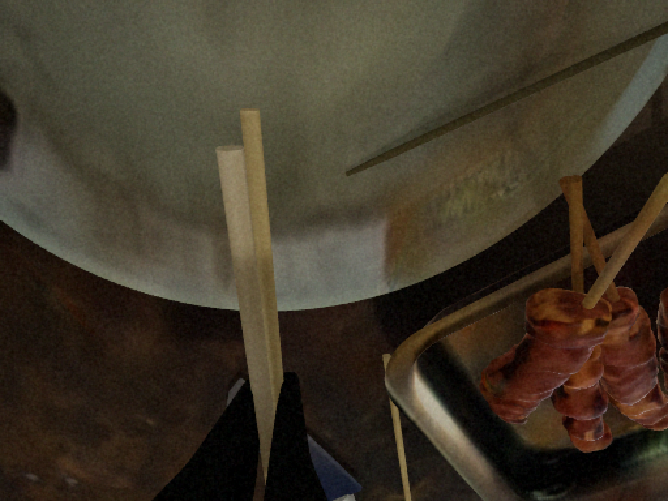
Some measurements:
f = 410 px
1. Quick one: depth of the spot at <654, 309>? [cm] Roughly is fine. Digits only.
23
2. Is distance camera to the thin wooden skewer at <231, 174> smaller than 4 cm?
No.
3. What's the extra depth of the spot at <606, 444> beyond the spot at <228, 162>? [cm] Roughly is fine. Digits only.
19
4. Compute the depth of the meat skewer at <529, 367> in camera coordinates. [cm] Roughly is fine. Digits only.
20
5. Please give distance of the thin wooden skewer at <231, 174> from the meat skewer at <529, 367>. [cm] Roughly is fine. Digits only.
18
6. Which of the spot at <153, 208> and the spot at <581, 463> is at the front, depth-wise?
spot at <153, 208>
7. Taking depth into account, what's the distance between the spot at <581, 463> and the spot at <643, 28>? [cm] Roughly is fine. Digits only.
28
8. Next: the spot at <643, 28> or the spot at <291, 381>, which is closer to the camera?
spot at <291, 381>
